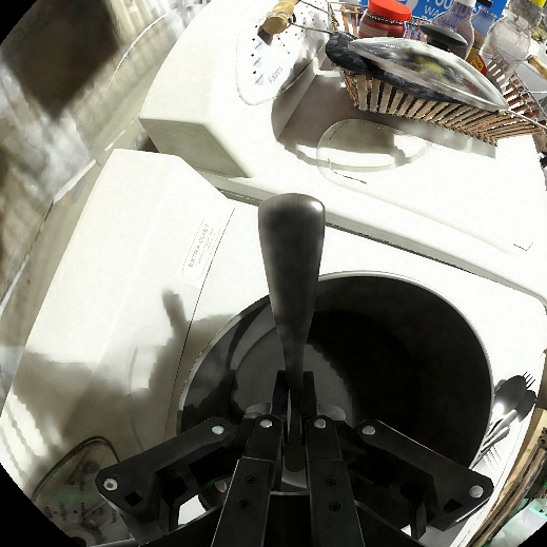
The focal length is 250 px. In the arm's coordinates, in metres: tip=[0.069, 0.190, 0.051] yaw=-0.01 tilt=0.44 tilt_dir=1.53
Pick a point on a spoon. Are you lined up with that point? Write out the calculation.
Spoon: at (501, 403)
Spot straight below the gripper: (295, 362)
Offset right in the picture ≈ 0.233 m
Offset up in the picture ≈ -0.078 m
Picture right, in the arm's axes = (cos(yaw), sin(yaw)) = (cos(-0.01), sin(-0.01)) = (1.000, -0.010)
Picture up, in the arm's axes = (-sin(yaw), cos(yaw)) = (0.010, 1.000)
Move = offset right × picture right + offset up × picture up = 0.233 × (1.000, -0.010) + (-0.078) × (0.010, 1.000) = (0.232, -0.080) m
New position = tip + move = (0.069, 0.190) + (0.232, -0.080) = (0.301, 0.110) m
Length of the move = √(0.232² + (-0.080)²) = 0.245 m
Lined up (within 0.02 m)? 0.245 ≥ 0.02, so no
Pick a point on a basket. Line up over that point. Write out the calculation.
Basket: at (516, 127)
Spot straight below the gripper: (295, 362)
Offset right in the picture ≈ 0.297 m
Offset up in the picture ≈ 0.259 m
Picture right, in the arm's axes = (cos(yaw), sin(yaw)) = (cos(-0.01), sin(-0.01)) = (1.000, -0.010)
Picture up, in the arm's axes = (-sin(yaw), cos(yaw)) = (0.010, 1.000)
Move = offset right × picture right + offset up × picture up = 0.297 × (1.000, -0.010) + 0.259 × (0.010, 1.000) = (0.300, 0.256) m
New position = tip + move = (0.069, 0.190) + (0.300, 0.256) = (0.369, 0.446) m
Length of the move = √(0.300² + 0.256²) = 0.394 m
Lined up to begin with (within 0.02 m)? 0.394 ≥ 0.02, so no
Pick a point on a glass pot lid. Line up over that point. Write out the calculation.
Glass pot lid: at (460, 76)
Spot straight below the gripper: (295, 362)
Offset right in the picture ≈ 0.138 m
Offset up in the picture ≈ 0.217 m
Picture right, in the arm's axes = (cos(yaw), sin(yaw)) = (cos(-0.01), sin(-0.01)) = (1.000, -0.010)
Picture up, in the arm's axes = (-sin(yaw), cos(yaw)) = (0.010, 1.000)
Move = offset right × picture right + offset up × picture up = 0.138 × (1.000, -0.010) + 0.217 × (0.010, 1.000) = (0.140, 0.216) m
New position = tip + move = (0.069, 0.190) + (0.140, 0.216) = (0.209, 0.406) m
Length of the move = √(0.140² + 0.216²) = 0.257 m
Lined up to begin with (within 0.02 m)? 0.257 ≥ 0.02, so no
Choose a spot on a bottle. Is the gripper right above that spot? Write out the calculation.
Bottle: at (496, 62)
Spot straight below the gripper: (295, 362)
Offset right in the picture ≈ 0.253 m
Offset up in the picture ≈ 0.318 m
Picture right, in the arm's axes = (cos(yaw), sin(yaw)) = (cos(-0.01), sin(-0.01)) = (1.000, -0.010)
Picture up, in the arm's axes = (-sin(yaw), cos(yaw)) = (0.010, 1.000)
Move = offset right × picture right + offset up × picture up = 0.253 × (1.000, -0.010) + 0.318 × (0.010, 1.000) = (0.256, 0.315) m
New position = tip + move = (0.069, 0.190) + (0.256, 0.315) = (0.325, 0.505) m
Length of the move = √(0.256² + 0.315²) = 0.406 m
Lined up (within 0.02 m)? 0.406 ≥ 0.02, so no
